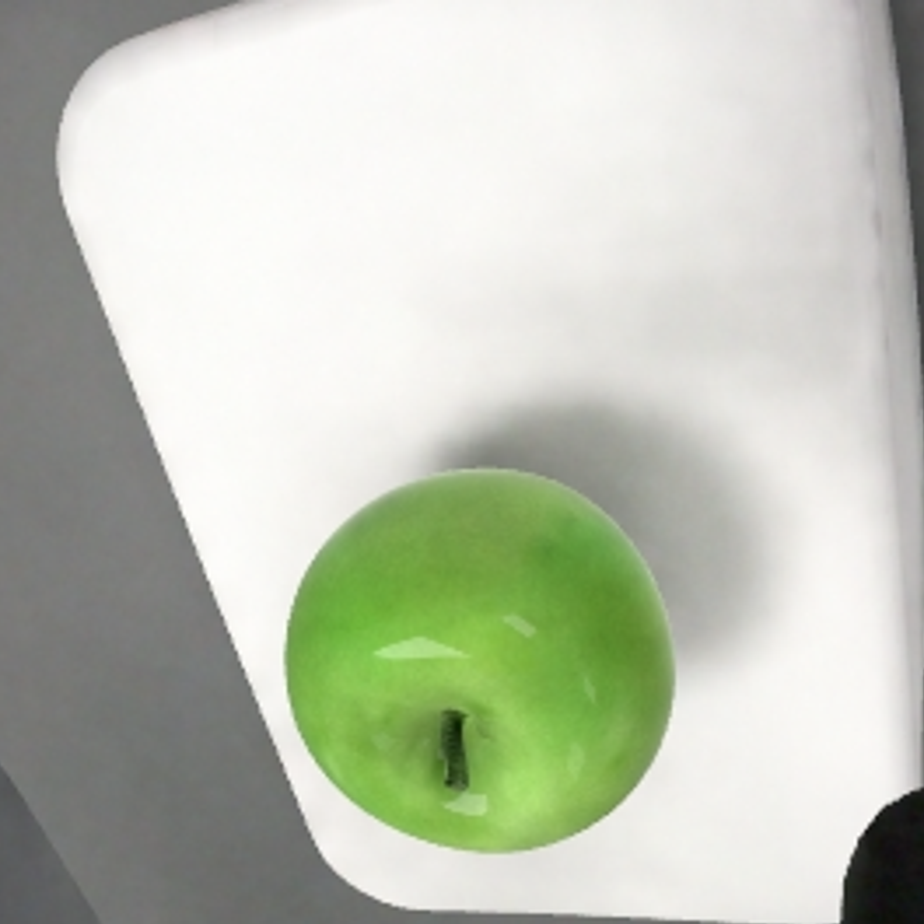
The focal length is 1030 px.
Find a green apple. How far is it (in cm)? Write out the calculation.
Location: (425, 642)
Edge pixels: (284, 661), (675, 661)
Span in pixels = 675 - 284 = 391 px
True span: about 7.7 cm
Distance = focal length * true span / span in pixels = 1030 * 7.7 / 391 = 20.3 cm
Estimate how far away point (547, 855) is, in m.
0.301
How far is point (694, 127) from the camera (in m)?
0.201
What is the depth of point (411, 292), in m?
0.231
